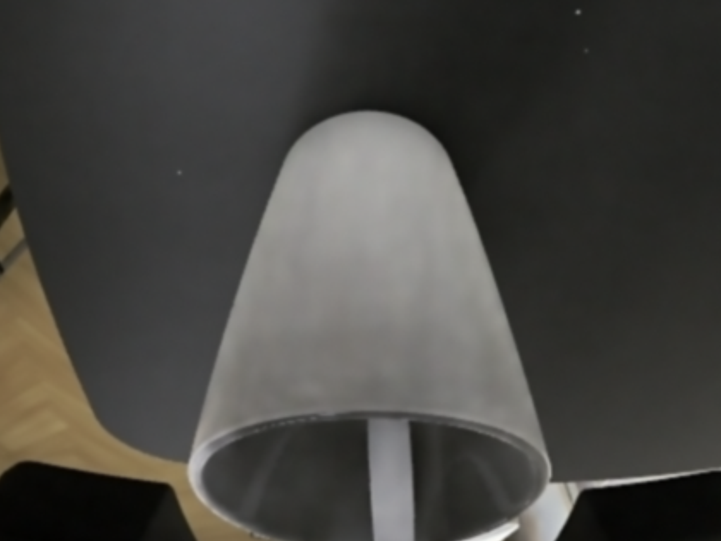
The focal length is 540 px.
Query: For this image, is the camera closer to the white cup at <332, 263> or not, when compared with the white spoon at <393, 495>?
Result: yep
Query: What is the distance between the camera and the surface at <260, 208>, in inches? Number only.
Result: 8.6
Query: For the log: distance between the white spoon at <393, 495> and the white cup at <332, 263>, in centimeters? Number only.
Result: 7.6
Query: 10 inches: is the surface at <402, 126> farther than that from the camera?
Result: nope
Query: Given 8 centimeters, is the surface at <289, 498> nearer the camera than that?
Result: nope
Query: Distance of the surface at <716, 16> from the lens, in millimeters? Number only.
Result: 154
